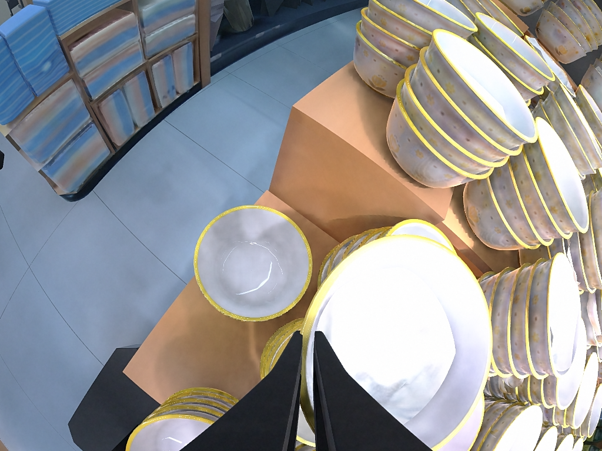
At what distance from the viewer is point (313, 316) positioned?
9.8 centimetres

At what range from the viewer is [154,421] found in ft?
0.466

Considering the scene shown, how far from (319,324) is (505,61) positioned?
0.299 metres

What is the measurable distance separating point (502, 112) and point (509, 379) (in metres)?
0.279

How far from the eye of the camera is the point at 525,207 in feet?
0.552

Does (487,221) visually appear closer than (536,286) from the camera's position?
No

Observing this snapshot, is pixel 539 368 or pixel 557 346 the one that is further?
pixel 557 346

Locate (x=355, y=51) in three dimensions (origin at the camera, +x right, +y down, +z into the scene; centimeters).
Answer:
(6.2, -20.0, 24.8)

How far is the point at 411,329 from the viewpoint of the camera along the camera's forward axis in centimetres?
15.6

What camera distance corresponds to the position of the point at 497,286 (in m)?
0.200

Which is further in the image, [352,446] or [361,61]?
[361,61]

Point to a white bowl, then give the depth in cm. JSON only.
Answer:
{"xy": [258, 270], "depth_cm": 30.6}

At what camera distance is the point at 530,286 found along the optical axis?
156 millimetres

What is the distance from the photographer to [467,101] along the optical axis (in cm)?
13.3

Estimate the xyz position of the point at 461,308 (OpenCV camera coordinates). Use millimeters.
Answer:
(99, 52, 135)

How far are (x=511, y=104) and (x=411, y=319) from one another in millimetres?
217

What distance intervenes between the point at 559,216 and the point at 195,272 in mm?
335

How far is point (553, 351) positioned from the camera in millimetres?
154
